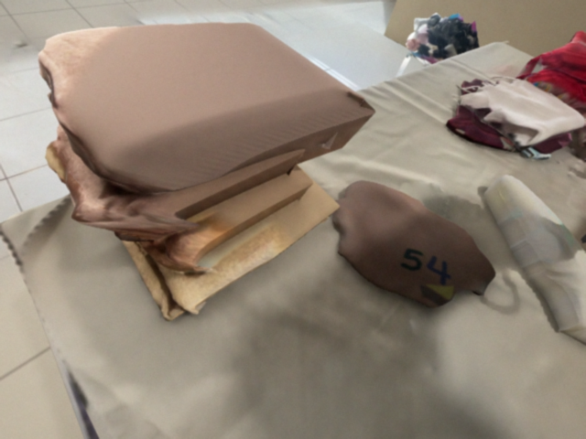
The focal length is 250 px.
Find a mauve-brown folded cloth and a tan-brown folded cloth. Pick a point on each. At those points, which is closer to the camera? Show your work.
Mauve-brown folded cloth: at (194, 89), depth ≈ 18.9 cm
Tan-brown folded cloth: at (215, 225), depth ≈ 24.0 cm
Compare the depths: 18.9 < 24.0
Answer: mauve-brown folded cloth
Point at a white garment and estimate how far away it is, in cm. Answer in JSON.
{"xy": [525, 123], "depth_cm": 53.7}
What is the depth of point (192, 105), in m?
0.18
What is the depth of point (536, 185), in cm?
51.6
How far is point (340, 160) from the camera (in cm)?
47.3
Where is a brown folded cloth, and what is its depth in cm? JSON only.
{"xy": [171, 208], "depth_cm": 20.1}
